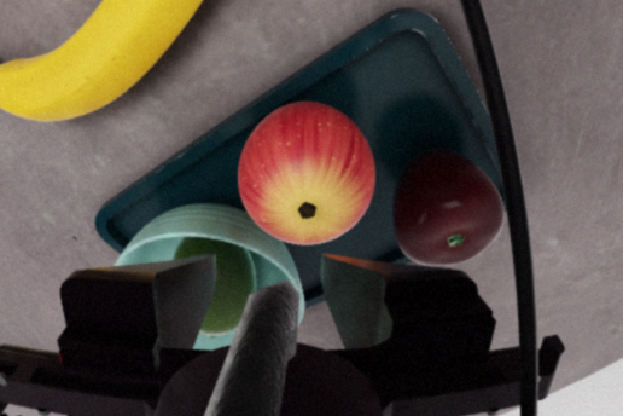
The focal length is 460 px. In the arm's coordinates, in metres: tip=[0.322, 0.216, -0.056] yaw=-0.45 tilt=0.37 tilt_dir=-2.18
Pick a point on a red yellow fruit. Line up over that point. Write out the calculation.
Red yellow fruit: pixel (293, 169)
Spot straight below the gripper: (271, 227)
Gap right in the picture ≈ 0.009 m
Gap up in the picture ≈ 0.033 m
Picture right, in the arm's axes = (cos(yaw), sin(yaw)) = (cos(-0.45), sin(-0.45)) = (0.900, -0.435)
Picture up, in the arm's axes = (-sin(yaw), cos(yaw)) = (0.435, 0.900)
Move = gap right × picture right + gap up × picture up = 0.009 × (0.900, -0.435) + 0.033 × (0.435, 0.900) = (0.022, 0.026) m
New position = tip + move = (0.322, 0.216) + (0.022, 0.026) = (0.344, 0.242) m
Distance to move = √(0.022² + 0.026²) = 0.034 m
Lined up already (within 0.02 m)? 0.034 ≥ 0.02, so no
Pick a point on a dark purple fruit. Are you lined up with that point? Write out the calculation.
Dark purple fruit: pixel (441, 200)
Spot straight below the gripper: (271, 227)
Gap right in the picture ≈ 0.084 m
Gap up in the picture ≈ 0.010 m
Picture right, in the arm's axes = (cos(yaw), sin(yaw)) = (cos(-0.45), sin(-0.45)) = (0.900, -0.435)
Picture up, in the arm's axes = (-sin(yaw), cos(yaw)) = (0.435, 0.900)
Move = gap right × picture right + gap up × picture up = 0.084 × (0.900, -0.435) + 0.010 × (0.435, 0.900) = (0.080, -0.028) m
New position = tip + move = (0.322, 0.216) + (0.080, -0.028) = (0.402, 0.188) m
Distance to move = √(0.080² + (-0.028)²) = 0.085 m
Lined up (within 0.02 m)? 0.085 ≥ 0.02, so no
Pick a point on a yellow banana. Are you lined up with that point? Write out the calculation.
Yellow banana: pixel (27, 91)
Spot straight below the gripper: (271, 227)
Gap right in the picture ≈ -0.134 m
Gap up in the picture ≈ 0.053 m
Picture right, in the arm's axes = (cos(yaw), sin(yaw)) = (cos(-0.45), sin(-0.45)) = (0.900, -0.435)
Picture up, in the arm's axes = (-sin(yaw), cos(yaw)) = (0.435, 0.900)
Move = gap right × picture right + gap up × picture up = -0.134 × (0.900, -0.435) + 0.053 × (0.435, 0.900) = (-0.098, 0.106) m
New position = tip + move = (0.322, 0.216) + (-0.098, 0.106) = (0.224, 0.322) m
Distance to move = √((-0.098)² + 0.106²) = 0.144 m
Lined up (within 0.02 m)? 0.144 ≥ 0.02, so no
